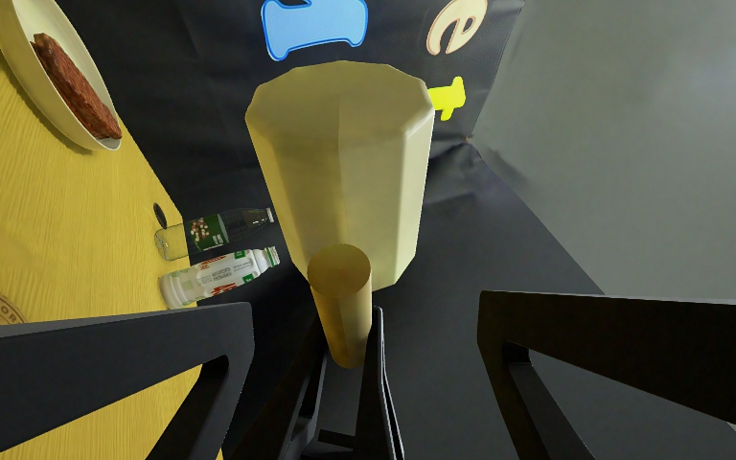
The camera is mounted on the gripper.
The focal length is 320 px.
Query: In this picture, how far from the camera is the white juice bottle at column 234, row 271 in cm? Tell me briefly.
Result: About 57.2 cm.
Query: How far are the reddish-brown steak at column 81, row 101 and the white juice bottle at column 234, row 271 from each other in cm? Answer in a sentence.
Result: The distance is about 31.6 cm.
Query: Say how far the mug at column 356, row 223 is from pixel column 354, row 344. Report lengths in cm. Tell me briefly.
Result: Around 5.3 cm.
